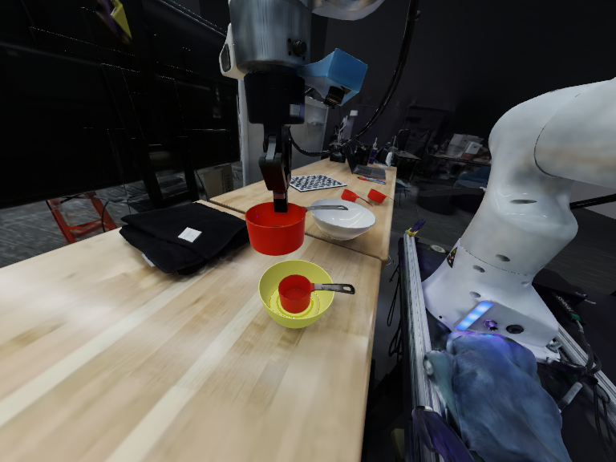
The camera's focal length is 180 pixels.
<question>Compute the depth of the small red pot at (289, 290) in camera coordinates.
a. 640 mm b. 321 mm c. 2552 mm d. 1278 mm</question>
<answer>b. 321 mm</answer>
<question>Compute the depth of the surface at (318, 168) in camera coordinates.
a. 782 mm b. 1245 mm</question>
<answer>b. 1245 mm</answer>
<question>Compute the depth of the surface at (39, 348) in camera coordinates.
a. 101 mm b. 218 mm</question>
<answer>b. 218 mm</answer>
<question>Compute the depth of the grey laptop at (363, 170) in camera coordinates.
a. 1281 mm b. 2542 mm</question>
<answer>a. 1281 mm</answer>
